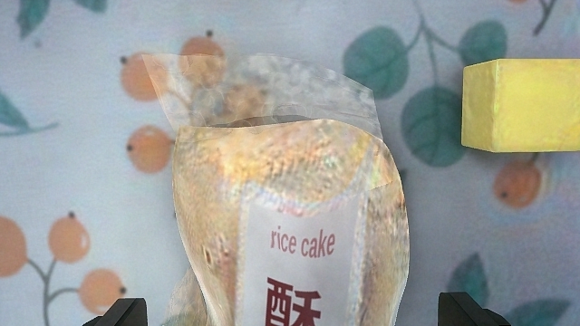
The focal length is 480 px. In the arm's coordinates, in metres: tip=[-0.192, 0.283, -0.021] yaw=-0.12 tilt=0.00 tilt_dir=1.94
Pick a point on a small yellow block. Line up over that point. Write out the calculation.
Small yellow block: at (550, 107)
Where the gripper would land: (292, 295)
Gap right in the picture ≈ 0.095 m
Gap up in the picture ≈ 0.062 m
Picture right, in the arm's axes = (cos(yaw), sin(yaw)) = (cos(-0.12), sin(-0.12)) = (0.993, -0.120)
Picture up, in the arm's axes = (-sin(yaw), cos(yaw)) = (0.120, 0.993)
Move = gap right · picture right + gap up · picture up = 0.095 · (0.993, -0.120) + 0.062 · (0.120, 0.993) = (0.102, 0.050) m
Target = tip + move = (-0.192, 0.283) + (0.102, 0.050) = (-0.090, 0.333) m
Distance to move = √(0.102² + 0.050²) = 0.114 m
Already lined up (within 0.02 m)? 0.114 ≥ 0.02, so no
